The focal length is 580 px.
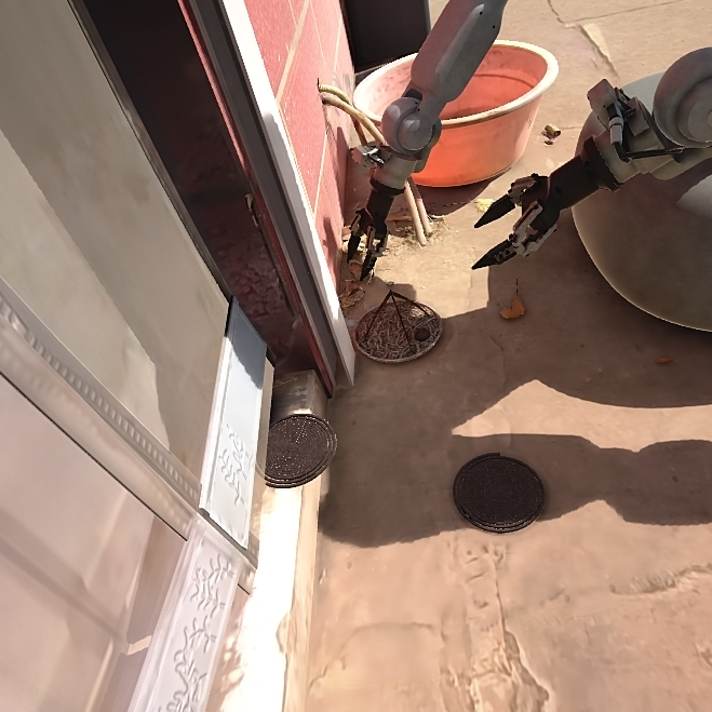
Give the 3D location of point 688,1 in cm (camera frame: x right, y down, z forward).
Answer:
(109.0, -116.0, 192.2)

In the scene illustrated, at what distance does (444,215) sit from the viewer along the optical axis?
4.307ft

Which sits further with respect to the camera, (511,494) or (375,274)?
(375,274)

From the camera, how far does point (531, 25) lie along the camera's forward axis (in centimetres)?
204.4

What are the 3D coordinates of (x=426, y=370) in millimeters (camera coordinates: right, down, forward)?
(119, 24, 986)

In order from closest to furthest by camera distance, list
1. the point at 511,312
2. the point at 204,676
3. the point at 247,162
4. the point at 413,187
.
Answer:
the point at 204,676 < the point at 247,162 < the point at 511,312 < the point at 413,187

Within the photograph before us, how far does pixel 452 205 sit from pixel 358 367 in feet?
1.729

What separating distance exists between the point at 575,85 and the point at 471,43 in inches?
33.09

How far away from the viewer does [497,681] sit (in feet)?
2.073

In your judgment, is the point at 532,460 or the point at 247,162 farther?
the point at 532,460

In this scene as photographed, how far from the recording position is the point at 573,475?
2.602 ft

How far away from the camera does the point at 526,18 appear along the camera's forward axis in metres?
2.097

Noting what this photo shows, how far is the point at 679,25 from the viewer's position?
1.806 metres

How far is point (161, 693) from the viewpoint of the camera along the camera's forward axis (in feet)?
1.561

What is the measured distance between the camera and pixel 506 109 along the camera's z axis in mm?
1204

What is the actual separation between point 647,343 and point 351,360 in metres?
0.485

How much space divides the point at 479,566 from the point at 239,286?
49.1 cm
